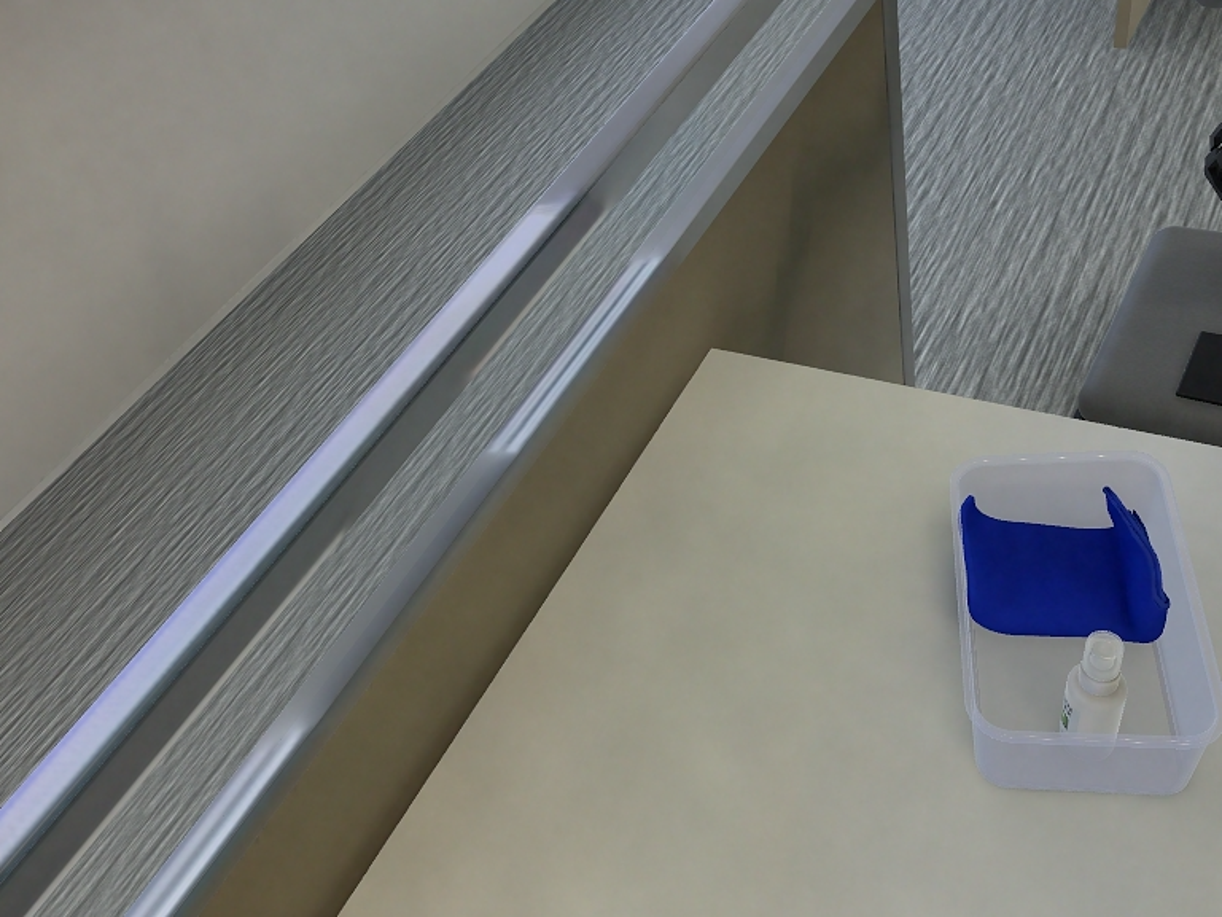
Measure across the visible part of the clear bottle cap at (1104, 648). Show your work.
True span ~ 3.3 cm
Edge pixels: (1099, 681), (1107, 630)
Span in pixels = sqrt((1107 - 1099)**2 + (681 - 630)**2) = 52 px
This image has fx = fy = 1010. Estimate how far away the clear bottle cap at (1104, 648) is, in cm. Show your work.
Distance from the camera = focal length * true span / span in pixels = 1010 * 3.3 / 52 = 64.1 cm
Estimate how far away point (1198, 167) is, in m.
2.172
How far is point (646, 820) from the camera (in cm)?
75.9
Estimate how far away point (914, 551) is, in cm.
85.4
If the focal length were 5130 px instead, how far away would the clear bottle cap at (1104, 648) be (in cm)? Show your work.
Distance from the camera = focal length * true span / span in pixels = 5130 * 3.3 / 52 = 325.6 cm
